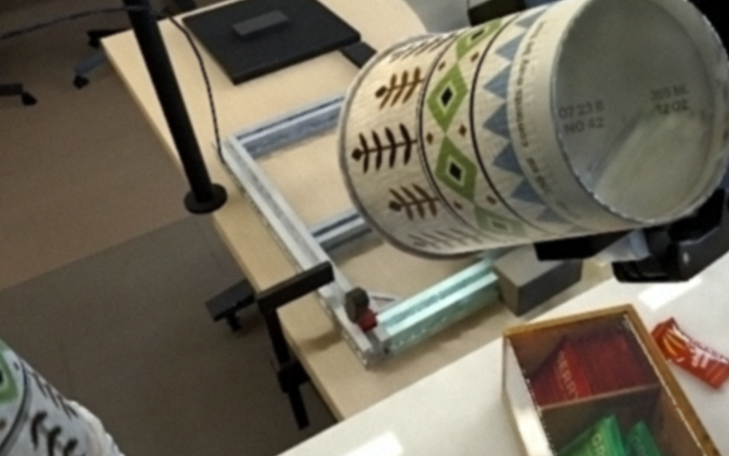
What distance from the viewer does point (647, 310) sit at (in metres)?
0.674

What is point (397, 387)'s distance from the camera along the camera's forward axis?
80.9 centimetres

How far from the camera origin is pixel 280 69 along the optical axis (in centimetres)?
136.7

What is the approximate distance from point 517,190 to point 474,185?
0.056 ft

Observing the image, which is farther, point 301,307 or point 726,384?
point 301,307

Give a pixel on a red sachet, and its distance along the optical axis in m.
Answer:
[669,340], 0.635 m

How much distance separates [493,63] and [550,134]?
0.102 feet

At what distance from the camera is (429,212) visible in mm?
224

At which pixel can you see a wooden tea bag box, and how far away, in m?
[615,444], 0.474 m

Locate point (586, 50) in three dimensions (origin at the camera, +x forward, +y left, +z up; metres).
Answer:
(0.170, -0.056, 0.044)

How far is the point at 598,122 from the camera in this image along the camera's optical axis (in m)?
0.171

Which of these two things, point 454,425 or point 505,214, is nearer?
point 505,214

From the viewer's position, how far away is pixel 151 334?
1.904 m

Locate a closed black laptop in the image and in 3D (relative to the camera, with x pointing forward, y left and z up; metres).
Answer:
(314, 41), at (1.397, 0.099, 0.375)

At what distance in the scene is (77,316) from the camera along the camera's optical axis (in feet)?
6.524

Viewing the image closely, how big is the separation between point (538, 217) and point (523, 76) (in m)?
0.039

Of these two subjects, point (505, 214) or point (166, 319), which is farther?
point (166, 319)

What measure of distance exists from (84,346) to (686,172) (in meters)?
1.936

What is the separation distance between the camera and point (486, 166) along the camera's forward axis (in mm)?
184

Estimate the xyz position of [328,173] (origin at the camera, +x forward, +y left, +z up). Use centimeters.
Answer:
(111.5, 5.7, 8.7)
